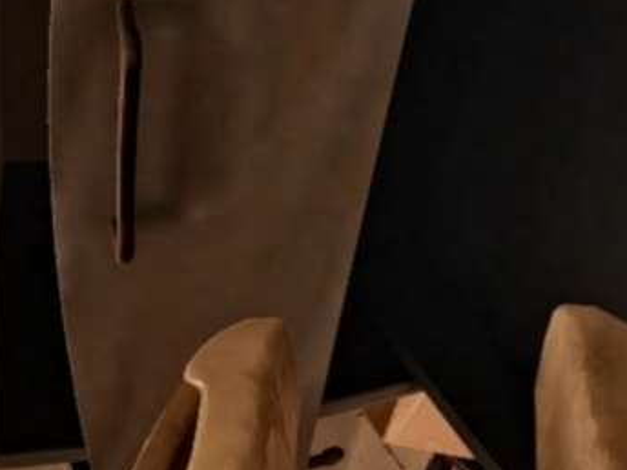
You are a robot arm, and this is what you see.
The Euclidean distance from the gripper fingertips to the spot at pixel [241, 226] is 18 cm.
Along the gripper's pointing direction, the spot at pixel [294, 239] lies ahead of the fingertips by 15 cm.
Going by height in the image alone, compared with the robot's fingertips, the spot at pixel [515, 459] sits lower.
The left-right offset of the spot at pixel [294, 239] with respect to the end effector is 5 cm to the left.
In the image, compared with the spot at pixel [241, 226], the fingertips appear lower.
